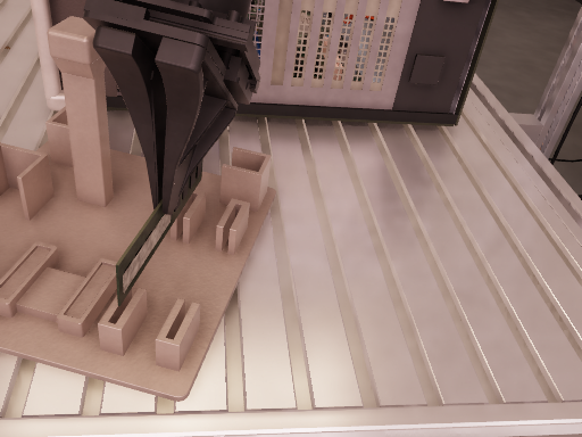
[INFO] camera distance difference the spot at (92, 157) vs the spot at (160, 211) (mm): 69
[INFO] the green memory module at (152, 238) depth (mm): 341
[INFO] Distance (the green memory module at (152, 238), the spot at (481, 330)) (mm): 233
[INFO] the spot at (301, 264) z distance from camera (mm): 428
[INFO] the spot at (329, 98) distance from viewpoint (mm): 583
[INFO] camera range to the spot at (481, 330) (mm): 399
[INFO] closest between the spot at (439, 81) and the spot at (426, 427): spot at (426, 427)
